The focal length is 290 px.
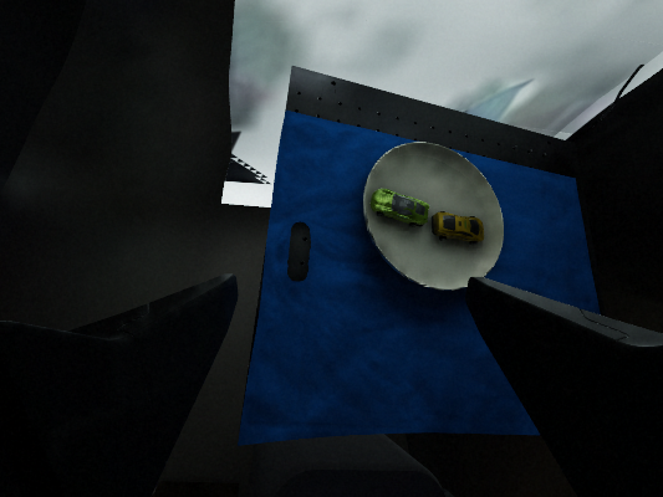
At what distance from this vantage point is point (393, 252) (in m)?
0.366

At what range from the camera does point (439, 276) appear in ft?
1.227

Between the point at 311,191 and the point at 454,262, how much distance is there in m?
0.207

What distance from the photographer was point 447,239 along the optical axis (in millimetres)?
392

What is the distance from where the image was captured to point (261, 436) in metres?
0.283

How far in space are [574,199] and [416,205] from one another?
1.005 feet

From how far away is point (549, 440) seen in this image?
0.247 feet

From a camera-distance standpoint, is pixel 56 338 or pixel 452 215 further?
pixel 452 215

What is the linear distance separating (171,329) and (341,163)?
343mm

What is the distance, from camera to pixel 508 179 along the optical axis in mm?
453

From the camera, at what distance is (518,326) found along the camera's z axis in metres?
0.084

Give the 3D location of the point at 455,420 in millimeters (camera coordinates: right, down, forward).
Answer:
(142, 196, 337)

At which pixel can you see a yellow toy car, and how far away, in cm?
(475, 231), 38.6 cm

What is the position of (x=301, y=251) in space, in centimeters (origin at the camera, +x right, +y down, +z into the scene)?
(-3.5, 0.3, 34.1)

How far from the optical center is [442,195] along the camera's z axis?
0.409m

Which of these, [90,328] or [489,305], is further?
[489,305]

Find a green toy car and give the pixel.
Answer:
(403, 208)

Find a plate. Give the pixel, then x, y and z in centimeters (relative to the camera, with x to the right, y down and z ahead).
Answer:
(450,190), at (16.7, -8.2, 41.5)

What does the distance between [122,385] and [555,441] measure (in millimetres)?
100

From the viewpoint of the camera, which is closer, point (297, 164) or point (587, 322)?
point (587, 322)
